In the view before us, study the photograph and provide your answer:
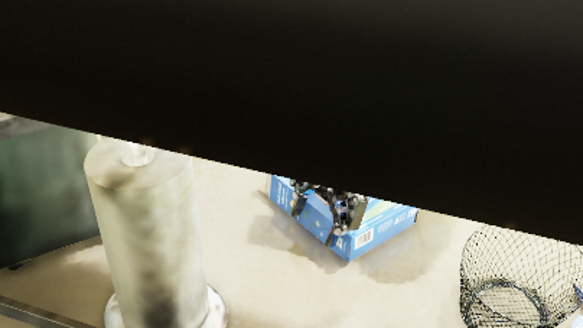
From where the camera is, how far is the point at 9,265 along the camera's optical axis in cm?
101.1

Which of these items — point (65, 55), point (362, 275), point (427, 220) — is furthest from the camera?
point (427, 220)

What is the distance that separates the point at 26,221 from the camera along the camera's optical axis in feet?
3.24

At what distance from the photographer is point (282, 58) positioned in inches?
18.86

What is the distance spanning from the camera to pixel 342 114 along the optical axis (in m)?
0.49

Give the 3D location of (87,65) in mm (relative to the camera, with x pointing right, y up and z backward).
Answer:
(-177, 85, -547)

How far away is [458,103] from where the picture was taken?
1.484 feet

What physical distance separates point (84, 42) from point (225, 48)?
13.2 cm

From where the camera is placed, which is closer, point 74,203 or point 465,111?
point 465,111

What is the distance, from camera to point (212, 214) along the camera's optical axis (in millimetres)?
1158

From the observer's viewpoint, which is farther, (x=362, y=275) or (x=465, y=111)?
(x=362, y=275)

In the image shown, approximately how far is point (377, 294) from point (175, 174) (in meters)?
0.42

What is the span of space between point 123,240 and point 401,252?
19.91 inches

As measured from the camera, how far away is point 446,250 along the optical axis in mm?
1098

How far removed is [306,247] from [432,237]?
22.2cm

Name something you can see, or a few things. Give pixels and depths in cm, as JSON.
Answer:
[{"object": "black wire mesh basket", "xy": [549, 324], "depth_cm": 84.3}, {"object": "white paper towel roll", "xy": [134, 210], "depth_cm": 74.8}]

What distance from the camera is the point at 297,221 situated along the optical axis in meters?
1.15

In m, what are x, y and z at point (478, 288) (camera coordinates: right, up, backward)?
(0.296, -0.197, -1.021)
